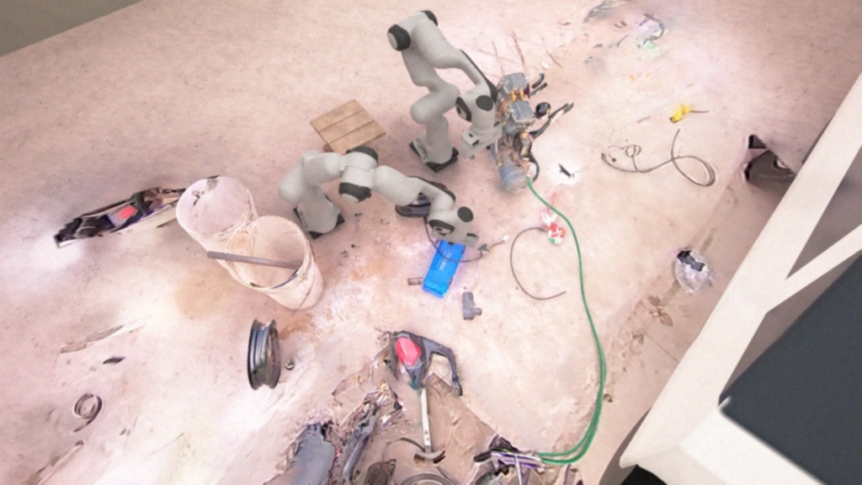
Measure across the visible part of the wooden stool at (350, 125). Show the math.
Real size: about 26.2 cm
Endpoints: (324, 139), (371, 116)
Size in pixels = sqrt((371 - 324)^2 + (139 - 116)^2) = 52 px
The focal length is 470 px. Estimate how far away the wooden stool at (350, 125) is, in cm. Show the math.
Distance from the camera = focal length * real size / size in pixels = 470 * 26.2 / 52 = 236.8 cm
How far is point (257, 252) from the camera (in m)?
1.951
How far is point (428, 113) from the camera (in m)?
2.059
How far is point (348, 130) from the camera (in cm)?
224.5
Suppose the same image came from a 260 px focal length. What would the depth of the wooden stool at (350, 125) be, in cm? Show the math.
Distance from the camera = focal length * real size / size in pixels = 260 * 26.2 / 52 = 131.0 cm
